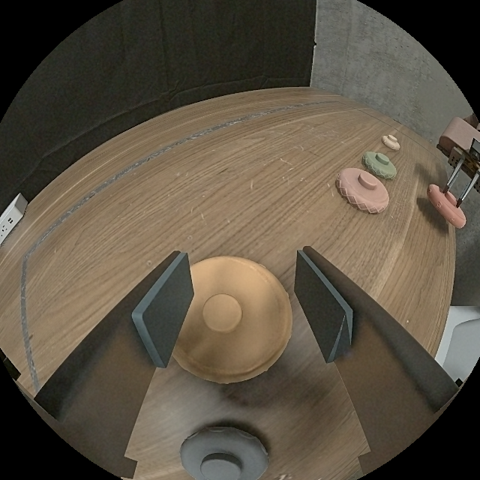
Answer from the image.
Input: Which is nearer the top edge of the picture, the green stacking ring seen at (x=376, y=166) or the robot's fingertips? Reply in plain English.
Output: The green stacking ring seen at (x=376, y=166) is closer to the top edge than the robot's fingertips.
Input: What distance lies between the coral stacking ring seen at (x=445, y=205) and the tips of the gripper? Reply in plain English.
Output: Roughly 0.277m.
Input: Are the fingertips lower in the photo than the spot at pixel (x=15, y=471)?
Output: Nope.
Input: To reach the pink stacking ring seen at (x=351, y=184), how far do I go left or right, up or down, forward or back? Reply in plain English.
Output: The move is 0.128m to the right, 0.046m up and 0.120m forward.
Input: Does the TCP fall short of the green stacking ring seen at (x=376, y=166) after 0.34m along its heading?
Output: nope
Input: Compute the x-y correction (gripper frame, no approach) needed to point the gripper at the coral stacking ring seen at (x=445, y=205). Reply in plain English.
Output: Aligning the claw with the coral stacking ring seen at (x=445, y=205) in gripper coordinates takes 0.266m to the right and 0.044m up.
